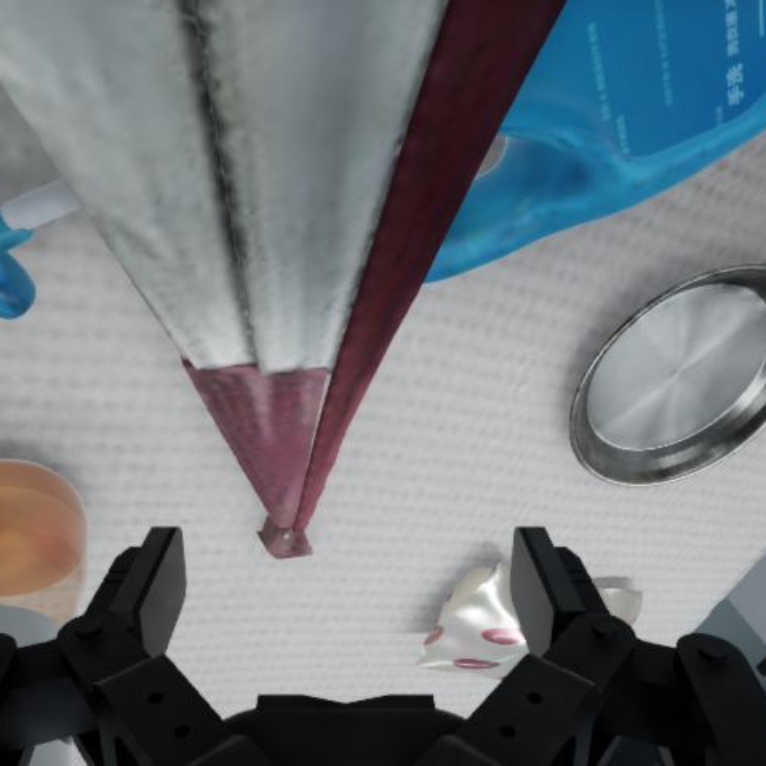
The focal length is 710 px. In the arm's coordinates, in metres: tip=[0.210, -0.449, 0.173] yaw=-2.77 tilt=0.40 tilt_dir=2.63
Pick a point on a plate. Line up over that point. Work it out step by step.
Plate: pixel (706, 365)
Spot straight below the gripper: (285, 359)
Offset right in the picture ~ 0.233 m
Offset up in the picture ~ -0.071 m
Picture right, in the arm's axes = (cos(yaw), sin(yaw)) = (cos(-2.77), sin(-2.77)) = (-0.932, -0.363)
Picture up, in the arm's axes = (-sin(yaw), cos(yaw)) = (0.363, -0.932)
Move = offset right * picture right + offset up * picture up = 0.233 * (-0.932, -0.363) + (-0.071) * (0.363, -0.932) = (-0.243, -0.018) m
Target = tip + move = (0.210, -0.449) + (-0.243, -0.018) = (-0.033, -0.467) m
Distance to move = sqrt((-0.243)**2 + (-0.018)**2) = 0.244 m
Lined up before moving (within 0.02 m)? 0.244 >= 0.02, so no
